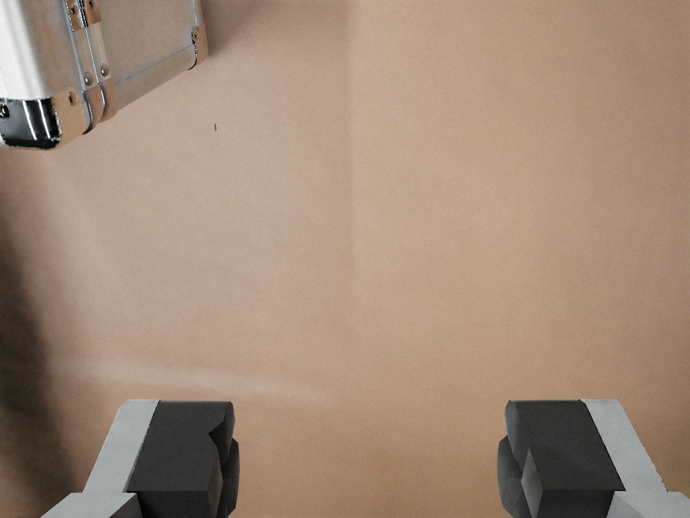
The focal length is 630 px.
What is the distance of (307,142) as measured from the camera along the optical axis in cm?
39.1

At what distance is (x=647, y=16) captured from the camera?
31.7 cm

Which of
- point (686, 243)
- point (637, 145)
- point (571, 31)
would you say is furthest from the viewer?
point (686, 243)

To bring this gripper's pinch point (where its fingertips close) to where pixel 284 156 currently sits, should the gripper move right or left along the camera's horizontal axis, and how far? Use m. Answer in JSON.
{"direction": "left", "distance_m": 0.042}

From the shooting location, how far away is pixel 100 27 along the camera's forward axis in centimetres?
26.2

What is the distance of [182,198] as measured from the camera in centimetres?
43.1

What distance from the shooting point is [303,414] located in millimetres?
508

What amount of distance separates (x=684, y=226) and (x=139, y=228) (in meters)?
0.357

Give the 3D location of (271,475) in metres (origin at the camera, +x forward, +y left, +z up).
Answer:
(0.554, 0.064, -0.190)

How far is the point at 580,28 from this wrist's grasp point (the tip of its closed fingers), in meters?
0.299

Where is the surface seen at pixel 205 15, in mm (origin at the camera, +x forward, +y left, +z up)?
(364, 81, 141)

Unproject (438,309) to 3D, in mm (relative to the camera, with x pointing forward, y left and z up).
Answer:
(433, -64, -35)

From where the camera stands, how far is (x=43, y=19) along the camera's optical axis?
22.9 cm

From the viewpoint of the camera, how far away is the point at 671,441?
448 mm

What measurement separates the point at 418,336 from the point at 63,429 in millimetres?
359

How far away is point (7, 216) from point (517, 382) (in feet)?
1.301

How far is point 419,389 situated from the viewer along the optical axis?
0.473m

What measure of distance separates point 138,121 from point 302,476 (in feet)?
1.067

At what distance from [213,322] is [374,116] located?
20.9cm

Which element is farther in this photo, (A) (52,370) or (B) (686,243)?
(A) (52,370)

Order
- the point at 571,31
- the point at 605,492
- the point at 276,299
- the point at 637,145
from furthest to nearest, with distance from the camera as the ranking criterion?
the point at 276,299
the point at 637,145
the point at 571,31
the point at 605,492

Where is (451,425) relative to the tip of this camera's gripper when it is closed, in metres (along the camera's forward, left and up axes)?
(0.391, -0.079, -0.103)

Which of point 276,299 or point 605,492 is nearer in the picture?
point 605,492

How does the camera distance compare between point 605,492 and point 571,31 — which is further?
point 571,31

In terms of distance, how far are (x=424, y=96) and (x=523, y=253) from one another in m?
0.118

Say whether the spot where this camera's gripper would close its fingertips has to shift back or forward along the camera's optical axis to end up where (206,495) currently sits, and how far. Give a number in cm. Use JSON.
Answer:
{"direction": "back", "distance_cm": 2.0}

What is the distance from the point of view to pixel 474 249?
0.404m
